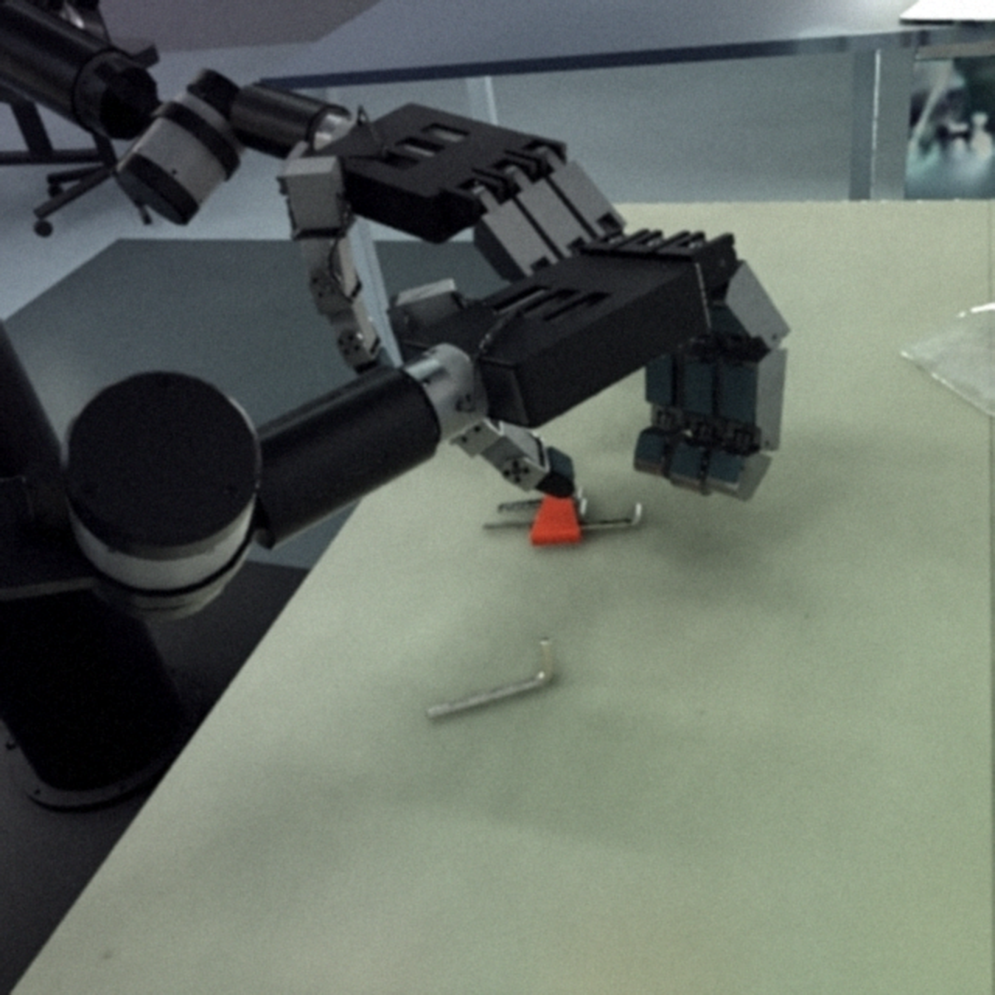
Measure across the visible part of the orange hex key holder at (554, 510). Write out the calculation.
Actual span ≈ 2.5 cm
Edge pixels: (535, 520), (575, 517)
Apparent span = √((575 - 535)² + (520 - 517)²) = 40 px
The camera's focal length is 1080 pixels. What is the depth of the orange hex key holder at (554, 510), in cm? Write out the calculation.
Depth = focal length · actual span / apparent span = 1080 · 2.5 / 40 = 67.5 cm
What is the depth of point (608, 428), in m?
0.772
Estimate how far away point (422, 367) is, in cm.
50.3
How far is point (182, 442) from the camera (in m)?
0.373
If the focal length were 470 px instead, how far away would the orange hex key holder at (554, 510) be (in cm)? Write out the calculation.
Depth = focal length · actual span / apparent span = 470 · 2.5 / 40 = 29.4 cm
